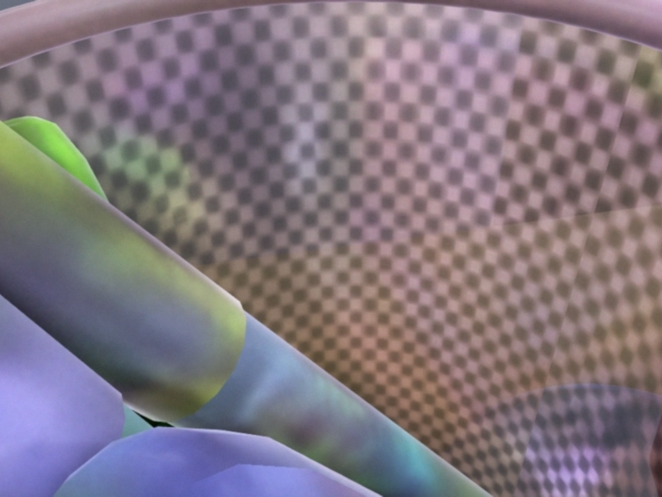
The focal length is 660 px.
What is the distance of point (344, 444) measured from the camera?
0.07 m

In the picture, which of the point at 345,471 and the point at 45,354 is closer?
the point at 45,354

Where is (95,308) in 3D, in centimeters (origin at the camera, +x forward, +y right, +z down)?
(4.7, -1.6, 0.4)

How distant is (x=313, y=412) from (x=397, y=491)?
1.7cm

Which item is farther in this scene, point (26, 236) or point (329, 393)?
point (329, 393)

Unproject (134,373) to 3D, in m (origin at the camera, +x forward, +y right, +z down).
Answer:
(0.051, -0.015, 0.009)

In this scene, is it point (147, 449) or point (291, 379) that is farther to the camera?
point (291, 379)

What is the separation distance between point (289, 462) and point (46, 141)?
0.05m

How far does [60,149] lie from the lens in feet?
0.21

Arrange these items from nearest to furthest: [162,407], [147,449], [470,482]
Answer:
[147,449], [162,407], [470,482]

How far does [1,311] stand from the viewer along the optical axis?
36 millimetres

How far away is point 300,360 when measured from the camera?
0.208 feet

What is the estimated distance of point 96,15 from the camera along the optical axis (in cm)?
7.4

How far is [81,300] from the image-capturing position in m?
0.05

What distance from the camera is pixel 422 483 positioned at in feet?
0.25

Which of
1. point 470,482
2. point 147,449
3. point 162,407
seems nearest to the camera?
point 147,449

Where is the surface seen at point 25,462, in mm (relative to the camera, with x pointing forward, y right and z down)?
(34, -15, 11)

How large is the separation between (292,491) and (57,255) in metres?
0.03

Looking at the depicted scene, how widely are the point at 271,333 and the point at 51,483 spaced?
28 mm

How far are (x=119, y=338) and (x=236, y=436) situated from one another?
0.02 m

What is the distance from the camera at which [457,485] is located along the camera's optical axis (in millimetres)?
82

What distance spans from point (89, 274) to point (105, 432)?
0.01m

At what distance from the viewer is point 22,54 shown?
0.07 metres
